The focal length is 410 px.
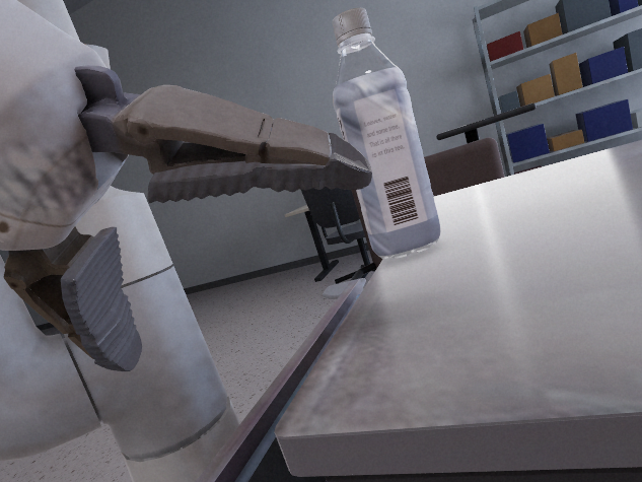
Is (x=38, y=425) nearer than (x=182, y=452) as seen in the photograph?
Yes

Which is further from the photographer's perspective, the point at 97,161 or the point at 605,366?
the point at 97,161

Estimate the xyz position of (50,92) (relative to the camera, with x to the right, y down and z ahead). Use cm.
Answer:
(-9.1, -5.0, 14.4)

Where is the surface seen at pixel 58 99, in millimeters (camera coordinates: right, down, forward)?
(-90, -48, 146)

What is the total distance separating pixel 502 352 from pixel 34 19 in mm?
220

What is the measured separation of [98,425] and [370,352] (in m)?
0.454

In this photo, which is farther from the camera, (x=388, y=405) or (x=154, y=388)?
(x=154, y=388)

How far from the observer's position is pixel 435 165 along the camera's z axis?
3.778 ft

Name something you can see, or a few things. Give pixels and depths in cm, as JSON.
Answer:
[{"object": "small table", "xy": [469, 132], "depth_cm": 129.7}, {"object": "clear plastic bottle", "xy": [390, 209], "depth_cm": 34.5}]

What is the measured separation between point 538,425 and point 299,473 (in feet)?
0.285

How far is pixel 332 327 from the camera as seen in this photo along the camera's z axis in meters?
0.603

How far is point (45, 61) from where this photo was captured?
0.483ft

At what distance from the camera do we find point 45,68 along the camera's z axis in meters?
0.145

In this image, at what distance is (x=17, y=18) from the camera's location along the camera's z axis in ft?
0.509

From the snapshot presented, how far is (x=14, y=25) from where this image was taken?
0.495 feet

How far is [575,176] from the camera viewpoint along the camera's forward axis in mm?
480

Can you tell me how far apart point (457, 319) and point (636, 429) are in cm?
9.6

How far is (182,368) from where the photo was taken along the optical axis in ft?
1.731
